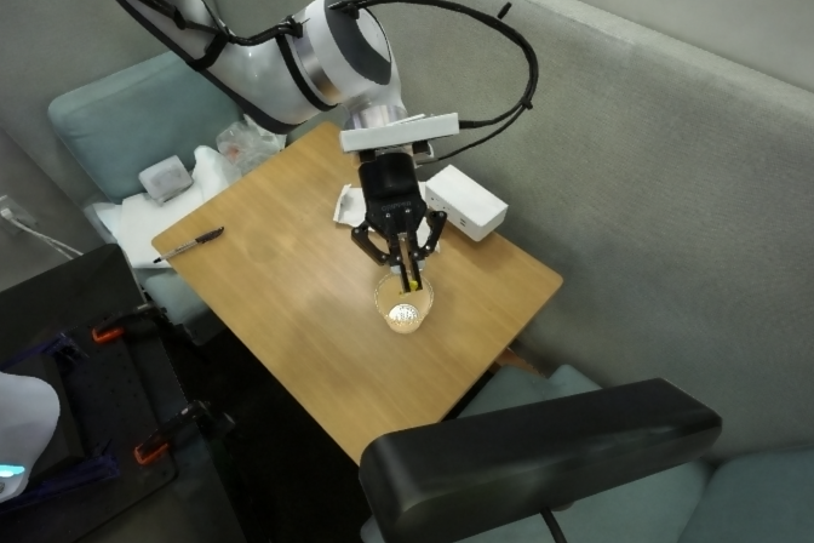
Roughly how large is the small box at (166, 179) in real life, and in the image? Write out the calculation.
Real size ≈ 12.3 cm
Opposite edges: (148, 192), (184, 168)
Size in pixels = √((184 - 148)² + (192 - 168)²) = 43 px
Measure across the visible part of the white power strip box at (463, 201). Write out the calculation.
Real size ≈ 14.8 cm
Opposite edges: (432, 177), (496, 227)
Size in pixels = √((496 - 432)² + (227 - 177)²) = 81 px
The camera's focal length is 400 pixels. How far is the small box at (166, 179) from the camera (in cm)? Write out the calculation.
Depth = focal length × real size / size in pixels = 400 × 12.3 / 43 = 114.4 cm
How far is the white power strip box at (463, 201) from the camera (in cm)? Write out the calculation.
Depth = focal length × real size / size in pixels = 400 × 14.8 / 81 = 73.1 cm
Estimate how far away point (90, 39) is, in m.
0.985
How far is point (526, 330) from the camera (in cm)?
107.1
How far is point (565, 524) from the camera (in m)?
0.801
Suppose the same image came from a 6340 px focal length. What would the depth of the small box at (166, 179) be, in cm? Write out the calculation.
Depth = focal length × real size / size in pixels = 6340 × 12.3 / 43 = 1813.5 cm
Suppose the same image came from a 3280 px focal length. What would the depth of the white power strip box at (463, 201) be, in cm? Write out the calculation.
Depth = focal length × real size / size in pixels = 3280 × 14.8 / 81 = 599.3 cm
